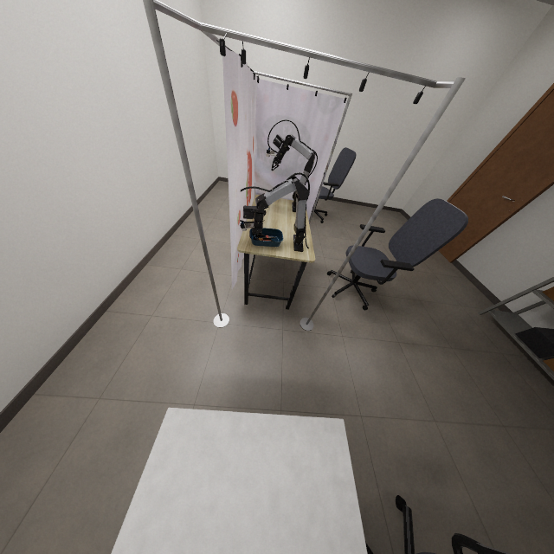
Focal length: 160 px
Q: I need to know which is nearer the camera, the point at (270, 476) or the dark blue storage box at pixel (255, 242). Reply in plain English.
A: I'd say the point at (270, 476).
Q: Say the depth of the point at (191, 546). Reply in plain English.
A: Roughly 37.3 cm.
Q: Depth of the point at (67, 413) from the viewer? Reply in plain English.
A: Roughly 98.4 cm from the viewpoint.
